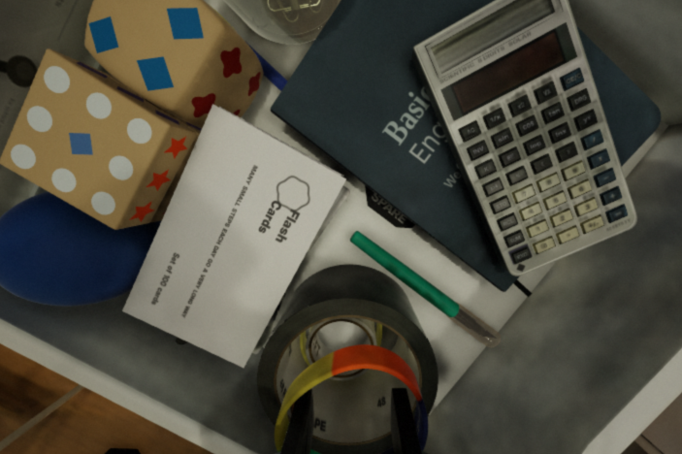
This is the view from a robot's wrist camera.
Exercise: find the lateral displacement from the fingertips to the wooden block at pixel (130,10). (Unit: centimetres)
9 to the left

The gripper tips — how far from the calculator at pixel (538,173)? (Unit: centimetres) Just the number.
15

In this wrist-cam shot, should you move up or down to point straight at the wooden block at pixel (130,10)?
up

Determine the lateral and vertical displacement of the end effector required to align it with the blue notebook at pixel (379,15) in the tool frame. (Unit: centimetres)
1 to the right, 19 up

